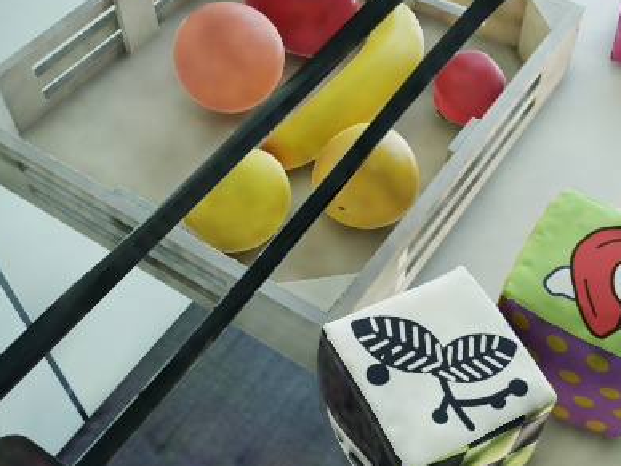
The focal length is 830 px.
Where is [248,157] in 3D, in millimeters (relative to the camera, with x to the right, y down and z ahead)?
(-34, -42, 465)

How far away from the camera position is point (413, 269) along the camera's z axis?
1.550 ft

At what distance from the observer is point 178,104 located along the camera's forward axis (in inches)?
22.48

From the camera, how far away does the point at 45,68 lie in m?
0.55

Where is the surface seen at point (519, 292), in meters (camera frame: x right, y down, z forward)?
(0.096, 0.027, 0.380)

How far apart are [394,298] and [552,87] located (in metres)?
0.26

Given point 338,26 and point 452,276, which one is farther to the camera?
point 338,26

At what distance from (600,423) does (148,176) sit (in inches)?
12.05

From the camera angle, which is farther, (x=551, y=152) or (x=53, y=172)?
(x=551, y=152)

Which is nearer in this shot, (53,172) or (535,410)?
(535,410)

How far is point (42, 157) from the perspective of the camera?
0.48 metres

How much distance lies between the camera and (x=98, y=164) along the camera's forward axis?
540 mm

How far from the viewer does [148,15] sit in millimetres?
601

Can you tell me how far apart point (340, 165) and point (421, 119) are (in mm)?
386

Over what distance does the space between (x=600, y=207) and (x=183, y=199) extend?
0.30 metres

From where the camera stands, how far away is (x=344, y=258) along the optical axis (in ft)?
1.60

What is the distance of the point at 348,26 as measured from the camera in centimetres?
17.2

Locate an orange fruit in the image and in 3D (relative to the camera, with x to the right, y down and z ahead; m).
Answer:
[207, 61], at (-0.063, -0.105, 0.511)
